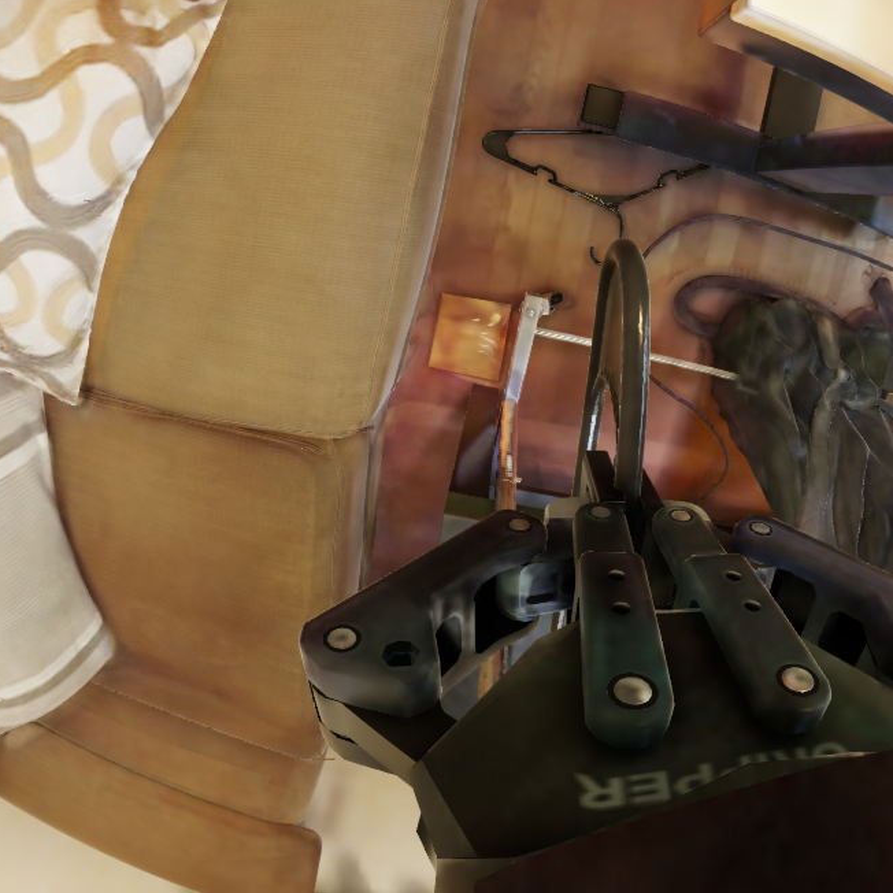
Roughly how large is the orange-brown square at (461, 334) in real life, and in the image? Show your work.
Actual size ~ 12.2 cm
Edge pixels: (435, 329), (505, 343)
Size in the image = sqrt((505 - 435)**2 + (343 - 329)**2) = 71 px
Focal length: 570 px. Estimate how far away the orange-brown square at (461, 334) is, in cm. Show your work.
Distance = focal length * actual size / size in the image = 570 * 12.2 / 71 = 97.9 cm
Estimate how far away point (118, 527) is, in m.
0.642
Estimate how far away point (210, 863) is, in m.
0.650
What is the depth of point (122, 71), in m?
0.308
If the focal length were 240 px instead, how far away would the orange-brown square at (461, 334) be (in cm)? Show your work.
Distance = focal length * actual size / size in the image = 240 * 12.2 / 71 = 41.2 cm
